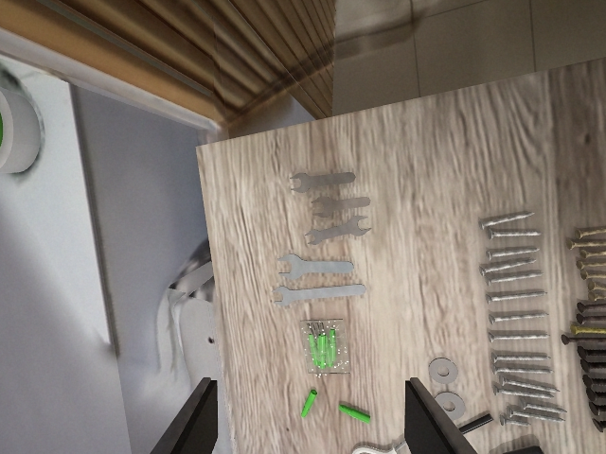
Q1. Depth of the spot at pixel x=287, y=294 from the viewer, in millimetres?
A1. 279mm

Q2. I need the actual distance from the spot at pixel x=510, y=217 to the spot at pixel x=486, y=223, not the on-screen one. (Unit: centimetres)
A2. 1.7cm

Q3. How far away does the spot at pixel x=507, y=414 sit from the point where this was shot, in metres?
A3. 0.231m

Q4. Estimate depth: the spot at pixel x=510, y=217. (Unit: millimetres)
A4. 219mm

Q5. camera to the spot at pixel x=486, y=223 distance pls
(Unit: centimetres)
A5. 22.3cm

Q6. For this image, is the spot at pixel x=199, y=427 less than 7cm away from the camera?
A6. No

